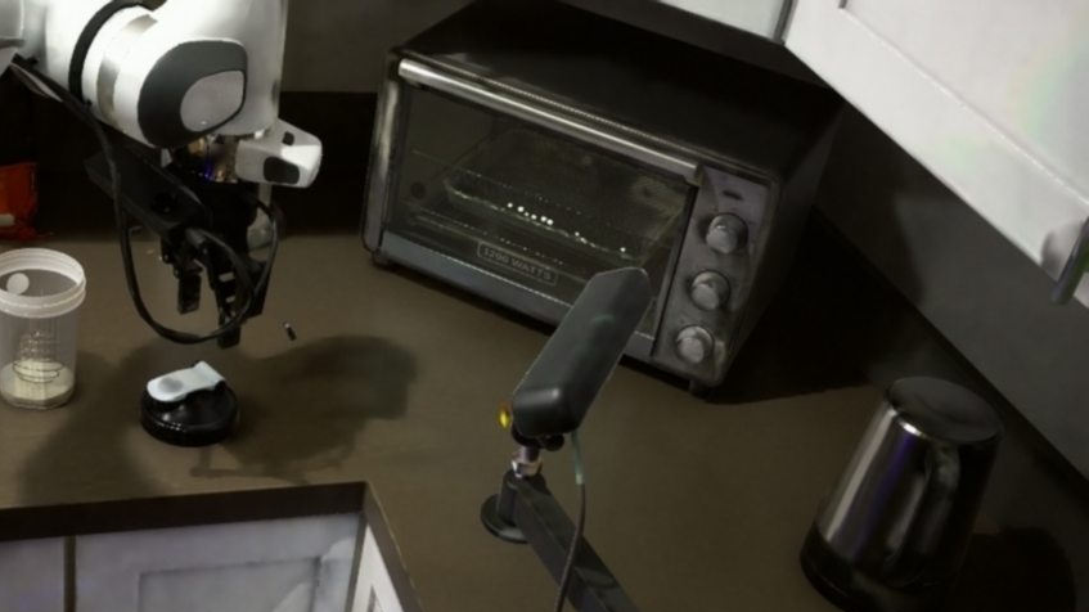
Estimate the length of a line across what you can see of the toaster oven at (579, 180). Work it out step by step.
Real span: about 49.2 cm
Opposite edges: (375, 112), (794, 253)
Span in the image = sqrt((794 - 375)^2 + (253 - 112)^2) = 442 px
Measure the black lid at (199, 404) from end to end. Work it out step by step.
Real span: about 9.7 cm
Opposite edges: (144, 429), (232, 390)
Span in the image = sqrt((232 - 144)^2 + (429 - 390)^2) = 96 px
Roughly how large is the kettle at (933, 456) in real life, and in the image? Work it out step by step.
Real span: about 18.4 cm
Opposite edges: (870, 571), (970, 390)
Span in the image = sqrt((970 - 870)^2 + (571 - 390)^2) = 207 px
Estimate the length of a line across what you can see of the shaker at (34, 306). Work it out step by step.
Real span: about 15.2 cm
Opposite edges: (34, 248), (34, 407)
Span in the image = 407 - 248 = 159 px
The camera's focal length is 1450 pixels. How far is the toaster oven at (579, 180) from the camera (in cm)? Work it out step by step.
Distance from the camera = focal length * real span / span in the image = 1450 * 49.2 / 442 = 161.4 cm
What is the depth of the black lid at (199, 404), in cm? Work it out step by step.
Distance from the camera = focal length * real span / span in the image = 1450 * 9.7 / 96 = 146.5 cm
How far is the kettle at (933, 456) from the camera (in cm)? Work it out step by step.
Distance from the camera = focal length * real span / span in the image = 1450 * 18.4 / 207 = 128.9 cm
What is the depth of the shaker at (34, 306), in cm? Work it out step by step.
Distance from the camera = focal length * real span / span in the image = 1450 * 15.2 / 159 = 138.6 cm
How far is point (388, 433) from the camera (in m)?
1.45
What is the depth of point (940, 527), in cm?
120.9
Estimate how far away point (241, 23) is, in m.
1.16
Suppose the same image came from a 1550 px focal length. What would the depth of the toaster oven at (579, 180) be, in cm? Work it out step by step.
Distance from the camera = focal length * real span / span in the image = 1550 * 49.2 / 442 = 172.5 cm
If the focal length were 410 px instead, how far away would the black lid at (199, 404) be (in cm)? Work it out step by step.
Distance from the camera = focal length * real span / span in the image = 410 * 9.7 / 96 = 41.4 cm
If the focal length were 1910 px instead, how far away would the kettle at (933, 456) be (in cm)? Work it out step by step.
Distance from the camera = focal length * real span / span in the image = 1910 * 18.4 / 207 = 169.8 cm
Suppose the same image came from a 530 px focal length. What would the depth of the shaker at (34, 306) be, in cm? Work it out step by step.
Distance from the camera = focal length * real span / span in the image = 530 * 15.2 / 159 = 50.7 cm
